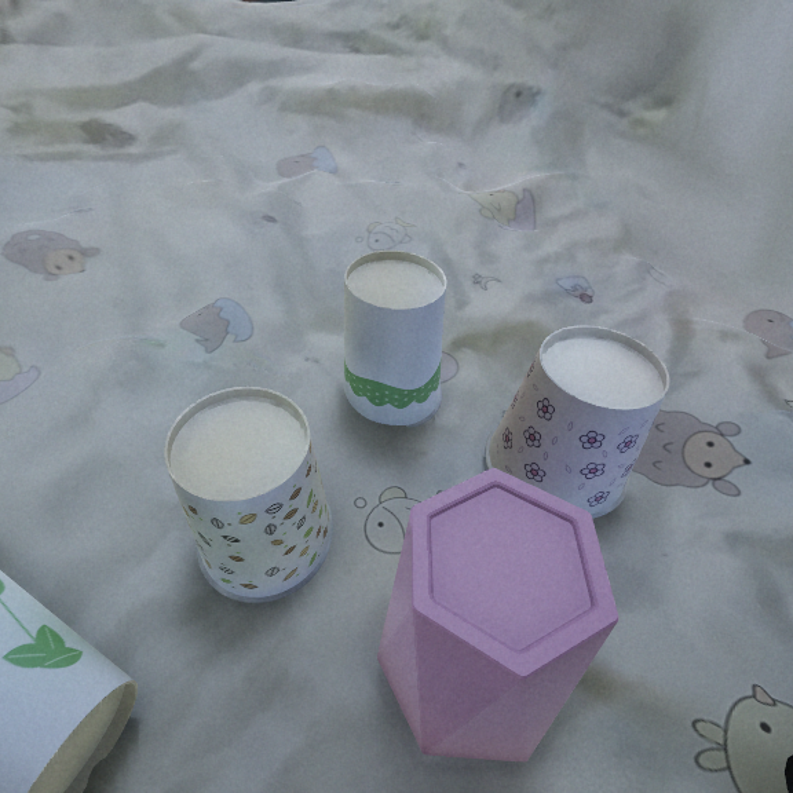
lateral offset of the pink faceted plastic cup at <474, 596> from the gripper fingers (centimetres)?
3.0 right

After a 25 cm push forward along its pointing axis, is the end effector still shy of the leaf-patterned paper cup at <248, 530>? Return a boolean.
False

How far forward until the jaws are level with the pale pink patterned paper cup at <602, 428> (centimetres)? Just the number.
13.6

